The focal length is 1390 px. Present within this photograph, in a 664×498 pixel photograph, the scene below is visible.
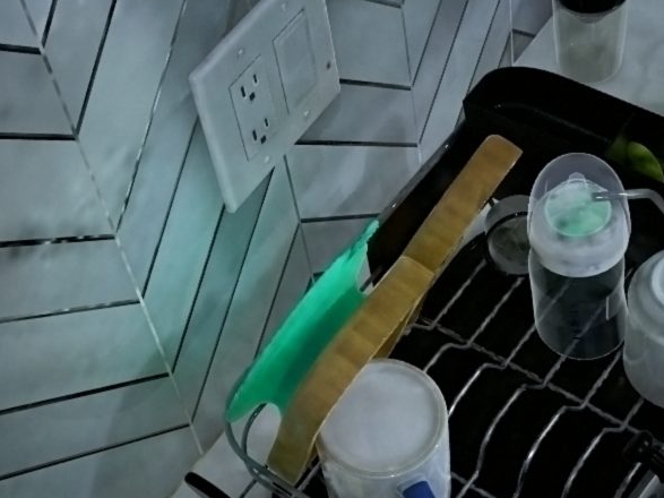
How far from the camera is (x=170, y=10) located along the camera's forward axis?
2.565 feet

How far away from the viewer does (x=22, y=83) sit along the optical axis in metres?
0.703

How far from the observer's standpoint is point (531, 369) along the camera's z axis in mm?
1019

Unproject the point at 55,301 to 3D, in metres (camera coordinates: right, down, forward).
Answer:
(-0.158, 0.030, 0.798)

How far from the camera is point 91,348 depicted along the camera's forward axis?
84.6 centimetres

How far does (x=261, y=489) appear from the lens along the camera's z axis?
996 mm

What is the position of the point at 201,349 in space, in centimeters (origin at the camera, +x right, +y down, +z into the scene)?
(-8.9, 6.9, 95.9)

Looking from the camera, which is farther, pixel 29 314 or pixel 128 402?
pixel 128 402

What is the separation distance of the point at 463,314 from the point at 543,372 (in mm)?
80

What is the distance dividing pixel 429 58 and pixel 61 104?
1.362 feet

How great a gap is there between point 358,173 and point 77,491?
0.322 m

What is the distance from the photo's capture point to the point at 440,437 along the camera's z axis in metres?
0.828

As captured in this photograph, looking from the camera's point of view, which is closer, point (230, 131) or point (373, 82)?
point (230, 131)

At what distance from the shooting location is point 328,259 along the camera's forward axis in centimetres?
107.0

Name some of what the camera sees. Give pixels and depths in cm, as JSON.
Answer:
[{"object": "glass", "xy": [595, 41], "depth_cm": 115.5}, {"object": "baby bottle", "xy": [593, 314], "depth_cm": 91.2}]

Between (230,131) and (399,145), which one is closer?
(230,131)

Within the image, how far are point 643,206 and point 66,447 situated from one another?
0.413m

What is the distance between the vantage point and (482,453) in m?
0.906
